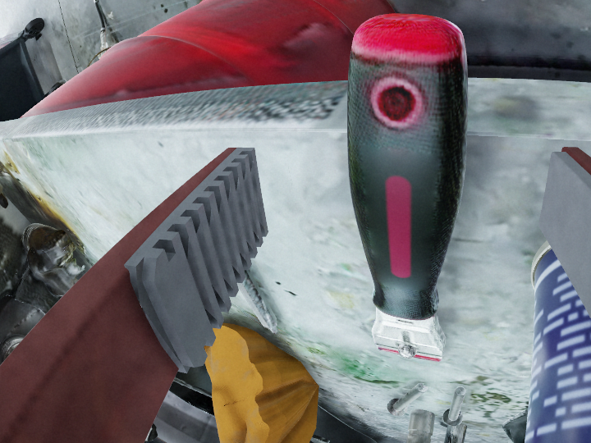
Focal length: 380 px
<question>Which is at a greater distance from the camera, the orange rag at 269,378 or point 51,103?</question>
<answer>point 51,103</answer>
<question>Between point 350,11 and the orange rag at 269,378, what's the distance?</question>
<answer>729 millimetres</answer>
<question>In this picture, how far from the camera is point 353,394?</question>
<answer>326 millimetres</answer>
